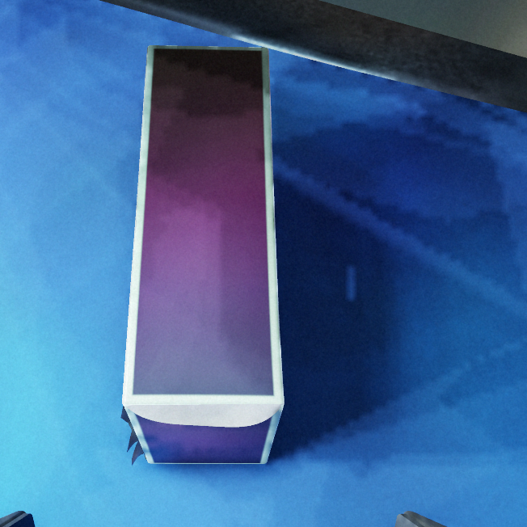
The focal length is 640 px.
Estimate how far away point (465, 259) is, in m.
0.23
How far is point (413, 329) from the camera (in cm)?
22.1
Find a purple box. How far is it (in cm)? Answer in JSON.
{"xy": [218, 366], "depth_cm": 15.0}
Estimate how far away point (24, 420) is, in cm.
20.5
